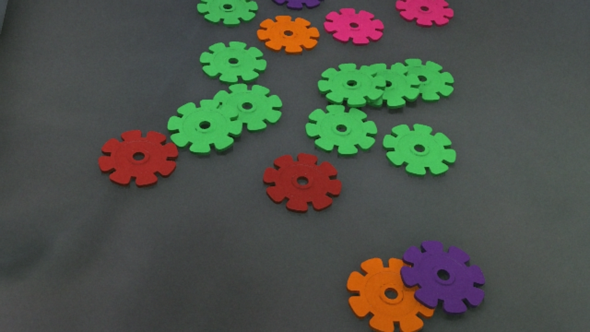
<question>Work out how far the orange snowflake block near (384, 310) is from the camera's viewpoint.</question>
<answer>~240 millimeters</answer>
<question>How far is the red snowflake block near (287, 192) from me, looking through this camera?</question>
<answer>~275 millimeters</answer>
<question>Would you say the pink snowflake block near (361, 38) sits under 800 millimeters away from the camera?</question>
<answer>Yes</answer>
